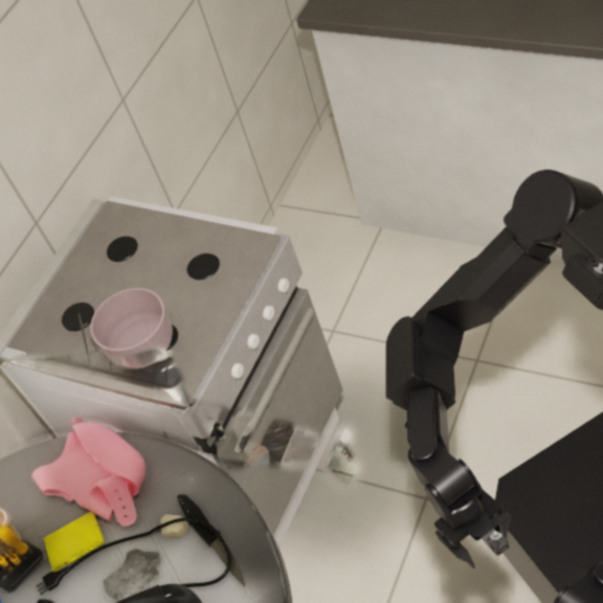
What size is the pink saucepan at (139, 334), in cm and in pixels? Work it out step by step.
Actual size ≈ 17.1 cm
Opposite edges: (108, 297), (159, 358)
Size in pixels = sqrt((159 - 108)^2 + (358 - 297)^2) = 80 px
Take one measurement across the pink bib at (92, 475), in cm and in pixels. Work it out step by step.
Actual size ≈ 17.8 cm
Opposite edges: (80, 506), (112, 429)
Size in pixels = sqrt((112 - 80)^2 + (506 - 429)^2) = 83 px
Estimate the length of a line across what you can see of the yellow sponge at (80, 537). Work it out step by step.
Actual size ≈ 11.6 cm
Opposite edges: (48, 556), (100, 526)
Size in pixels = sqrt((100 - 48)^2 + (556 - 526)^2) = 60 px
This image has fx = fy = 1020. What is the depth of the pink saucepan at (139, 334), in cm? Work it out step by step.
Distance = focal length * actual size / size in pixels = 1020 * 17.1 / 80 = 218.0 cm
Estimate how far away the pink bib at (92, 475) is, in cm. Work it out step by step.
Distance = focal length * actual size / size in pixels = 1020 * 17.8 / 83 = 218.7 cm
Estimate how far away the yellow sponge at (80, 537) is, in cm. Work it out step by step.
Distance = focal length * actual size / size in pixels = 1020 * 11.6 / 60 = 197.2 cm
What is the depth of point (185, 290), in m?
2.237
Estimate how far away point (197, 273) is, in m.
2.255
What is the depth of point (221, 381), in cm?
215.4
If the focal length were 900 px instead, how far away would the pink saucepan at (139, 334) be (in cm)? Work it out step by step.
Distance = focal length * actual size / size in pixels = 900 * 17.1 / 80 = 192.4 cm
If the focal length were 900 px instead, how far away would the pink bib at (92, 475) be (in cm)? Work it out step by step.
Distance = focal length * actual size / size in pixels = 900 * 17.8 / 83 = 193.0 cm
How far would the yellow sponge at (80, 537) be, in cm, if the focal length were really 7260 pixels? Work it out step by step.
Distance = focal length * actual size / size in pixels = 7260 * 11.6 / 60 = 1403.6 cm
